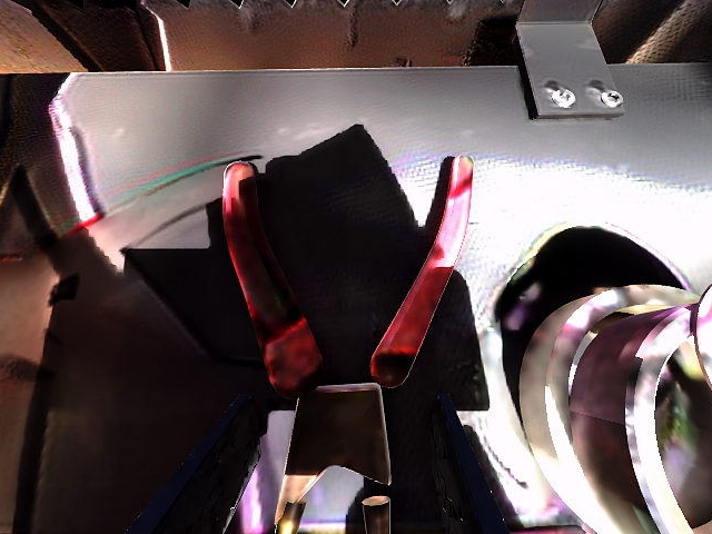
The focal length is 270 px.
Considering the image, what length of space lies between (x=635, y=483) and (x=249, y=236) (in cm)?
14.5

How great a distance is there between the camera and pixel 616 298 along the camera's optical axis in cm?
9.5

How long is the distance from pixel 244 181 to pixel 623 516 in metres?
0.182

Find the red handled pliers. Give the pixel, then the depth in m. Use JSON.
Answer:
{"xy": [327, 413], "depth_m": 0.096}

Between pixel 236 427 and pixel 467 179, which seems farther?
pixel 467 179

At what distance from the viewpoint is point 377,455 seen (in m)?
0.090

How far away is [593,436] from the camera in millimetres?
74

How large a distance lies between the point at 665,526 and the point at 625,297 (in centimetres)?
7.0

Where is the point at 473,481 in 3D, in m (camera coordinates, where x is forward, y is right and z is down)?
(0.063, 0.029, 0.052)

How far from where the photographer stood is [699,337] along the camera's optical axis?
6.6cm

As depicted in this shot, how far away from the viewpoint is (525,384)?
102mm

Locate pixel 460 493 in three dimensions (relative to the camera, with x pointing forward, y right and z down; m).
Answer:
(0.062, 0.025, 0.054)

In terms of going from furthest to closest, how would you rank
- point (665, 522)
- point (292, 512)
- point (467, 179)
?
point (467, 179)
point (292, 512)
point (665, 522)

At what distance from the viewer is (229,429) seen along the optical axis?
8.6cm

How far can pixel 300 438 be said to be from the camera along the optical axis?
0.311ft

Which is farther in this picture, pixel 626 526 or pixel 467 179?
pixel 467 179

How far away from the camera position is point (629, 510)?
0.064 m

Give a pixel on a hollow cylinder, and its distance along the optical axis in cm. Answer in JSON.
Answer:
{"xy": [599, 418], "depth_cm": 7.2}
